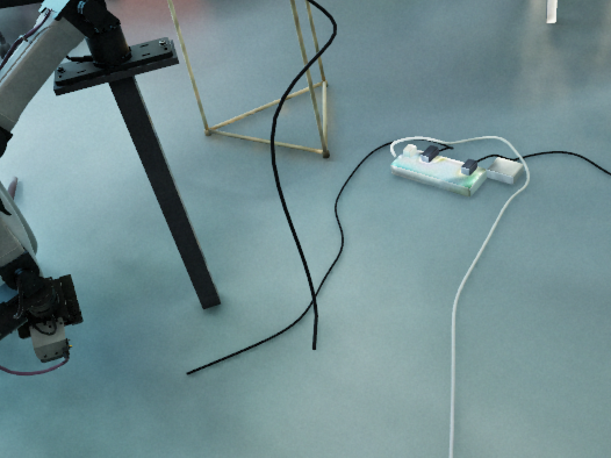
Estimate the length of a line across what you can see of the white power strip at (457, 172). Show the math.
Physical size ≈ 32.3 cm
Opposite edges: (394, 161), (514, 182)
Size in pixels = √((514 - 394)² + (182 - 161)²) = 122 px
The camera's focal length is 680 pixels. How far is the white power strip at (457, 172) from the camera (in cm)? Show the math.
Distance = focal length × physical size / size in pixels = 680 × 32.3 / 122 = 180.0 cm
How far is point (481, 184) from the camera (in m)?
1.762
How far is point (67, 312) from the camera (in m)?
1.333
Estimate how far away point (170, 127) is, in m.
2.207
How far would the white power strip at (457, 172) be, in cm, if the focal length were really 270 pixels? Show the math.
Distance = focal length × physical size / size in pixels = 270 × 32.3 / 122 = 71.5 cm
